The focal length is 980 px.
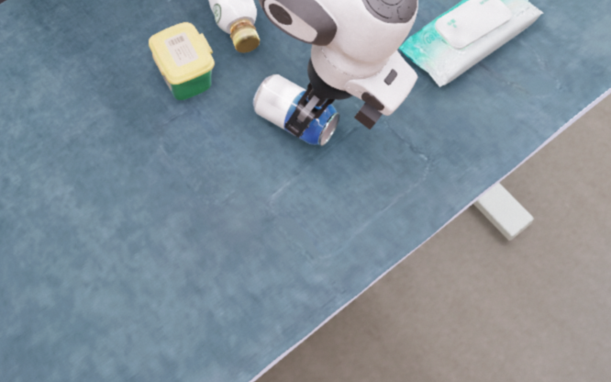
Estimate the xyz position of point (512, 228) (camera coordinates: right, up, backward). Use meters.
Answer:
(0.452, -0.081, -2.146)

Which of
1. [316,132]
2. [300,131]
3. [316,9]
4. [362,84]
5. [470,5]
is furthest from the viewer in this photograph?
[470,5]

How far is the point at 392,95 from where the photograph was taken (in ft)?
3.859

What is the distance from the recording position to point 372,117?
1.191m

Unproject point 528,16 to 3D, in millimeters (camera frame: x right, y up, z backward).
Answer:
(335, 260, -1468)

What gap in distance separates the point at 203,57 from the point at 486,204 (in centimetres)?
97.6

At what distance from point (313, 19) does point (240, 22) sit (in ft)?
1.292

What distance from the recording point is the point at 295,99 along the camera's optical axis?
1.370 metres

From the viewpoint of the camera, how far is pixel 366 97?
118.0 centimetres

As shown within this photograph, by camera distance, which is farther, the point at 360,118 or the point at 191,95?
the point at 191,95

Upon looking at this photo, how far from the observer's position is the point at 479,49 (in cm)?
144.2

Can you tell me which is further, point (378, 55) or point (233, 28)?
point (233, 28)

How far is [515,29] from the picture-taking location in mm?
1464

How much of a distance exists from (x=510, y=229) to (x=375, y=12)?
1.201 metres

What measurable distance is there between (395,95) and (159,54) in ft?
1.273

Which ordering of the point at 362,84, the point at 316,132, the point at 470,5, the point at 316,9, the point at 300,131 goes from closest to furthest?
the point at 316,9 → the point at 362,84 → the point at 300,131 → the point at 316,132 → the point at 470,5

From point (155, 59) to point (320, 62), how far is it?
329 mm

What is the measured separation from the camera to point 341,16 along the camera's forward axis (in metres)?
1.061

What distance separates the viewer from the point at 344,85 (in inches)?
46.32

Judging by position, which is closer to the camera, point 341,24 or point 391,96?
point 341,24

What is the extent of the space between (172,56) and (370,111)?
1.130 feet

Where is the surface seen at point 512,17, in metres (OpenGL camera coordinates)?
(0.308, 0.258, -1.460)

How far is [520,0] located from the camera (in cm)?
147.7
